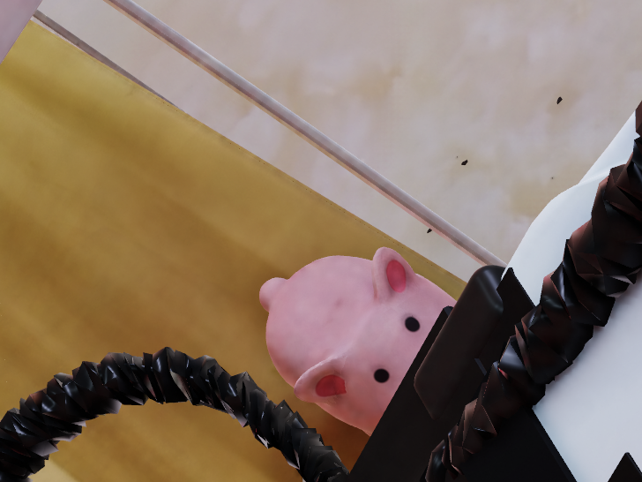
The distance between the lens and the point at column 141, row 144 is 79 cm.
Of the point at column 592, row 276 and the point at column 456, row 99, the one farther from the camera is the point at column 456, row 99.
The distance from the point at column 141, row 144 to the point at column 352, row 159 is 22 cm.
The camera sees the point at column 471, row 271 at a depth of 95 cm.
